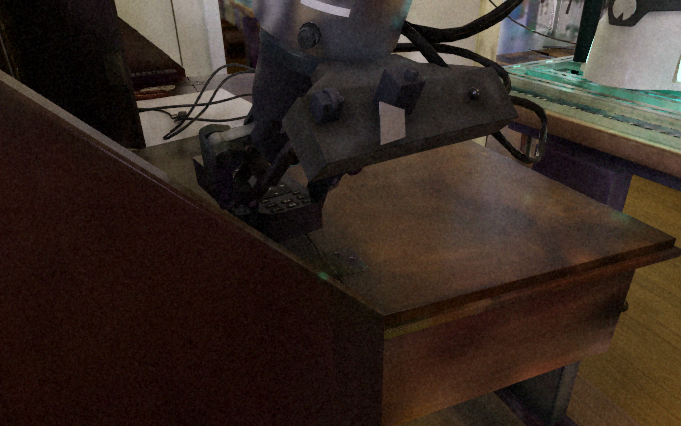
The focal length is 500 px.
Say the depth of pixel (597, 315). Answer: Close to 0.487 meters.
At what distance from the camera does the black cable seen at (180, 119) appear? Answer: 0.751 meters from the camera.
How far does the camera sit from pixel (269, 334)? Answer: I'd estimate 0.307 meters.
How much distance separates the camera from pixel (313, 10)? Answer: About 0.247 meters from the camera.
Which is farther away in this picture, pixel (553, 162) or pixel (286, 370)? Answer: Pixel (553, 162) is further.
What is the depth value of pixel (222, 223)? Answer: Around 0.263 meters.
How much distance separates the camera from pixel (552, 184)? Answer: It's roughly 0.604 meters from the lens.
